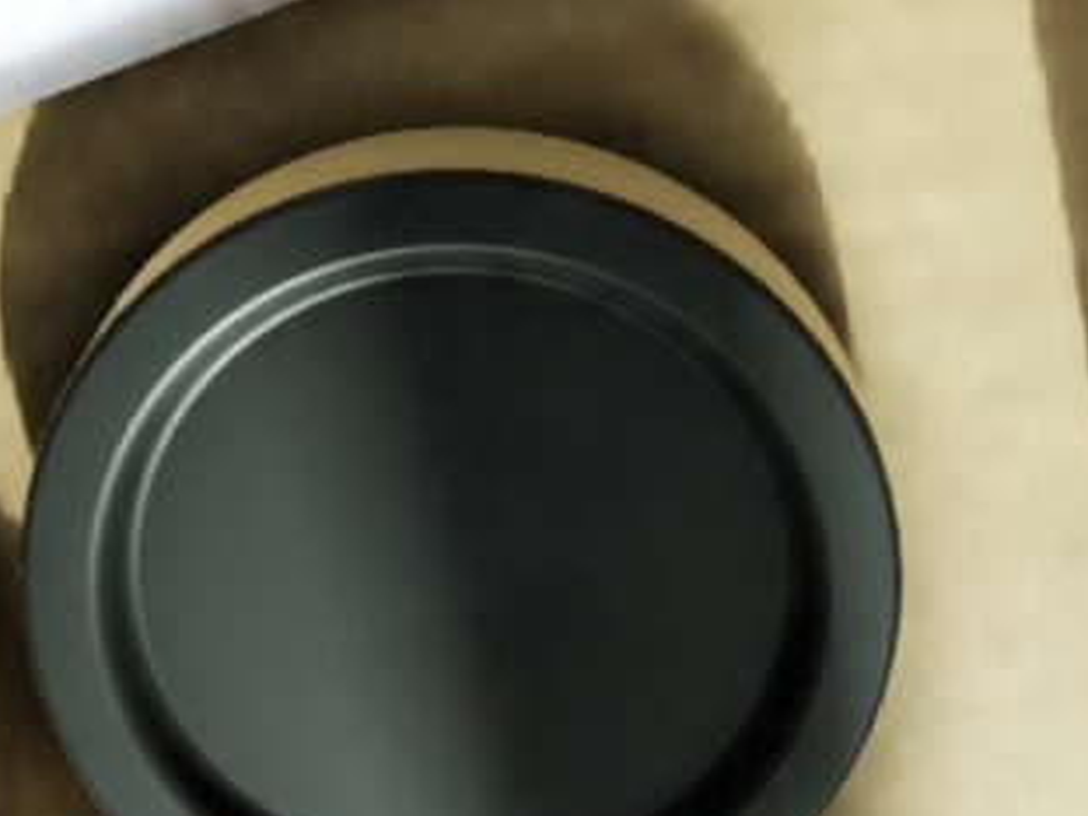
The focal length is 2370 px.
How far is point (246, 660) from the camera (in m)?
0.088
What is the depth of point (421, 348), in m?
0.084
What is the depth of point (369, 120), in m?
0.088
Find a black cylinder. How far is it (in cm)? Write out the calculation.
Pixel: (463, 576)
Edges: (24, 495), (891, 495)
Apparent span = 891 - 24 = 867 px
Physical span ≈ 3.1 cm
Depth = focal length · physical span / apparent span = 2370 · 3.1 / 867 = 8.5 cm
